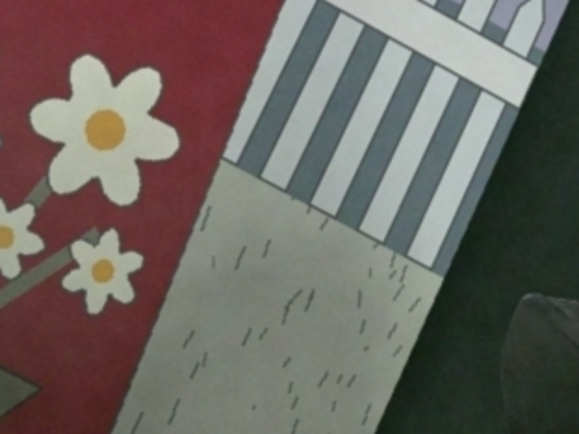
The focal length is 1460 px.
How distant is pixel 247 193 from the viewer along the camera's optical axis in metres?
0.18

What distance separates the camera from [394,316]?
188mm

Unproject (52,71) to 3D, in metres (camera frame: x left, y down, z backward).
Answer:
(0.029, -0.018, -0.179)

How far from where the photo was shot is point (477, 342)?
0.20 meters

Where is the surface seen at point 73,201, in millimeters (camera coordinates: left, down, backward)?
(27, -2, -178)

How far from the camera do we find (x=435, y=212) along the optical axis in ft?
0.63

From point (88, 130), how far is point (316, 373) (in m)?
0.04

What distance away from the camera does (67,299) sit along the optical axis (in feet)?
0.58

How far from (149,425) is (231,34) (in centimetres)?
5.1

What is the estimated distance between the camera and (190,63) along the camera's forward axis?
184 millimetres

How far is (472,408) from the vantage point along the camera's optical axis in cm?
20.4

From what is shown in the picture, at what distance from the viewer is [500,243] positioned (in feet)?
0.68

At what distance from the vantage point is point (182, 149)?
18.2 cm

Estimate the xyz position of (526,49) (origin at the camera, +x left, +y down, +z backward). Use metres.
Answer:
(-0.031, -0.022, -0.197)
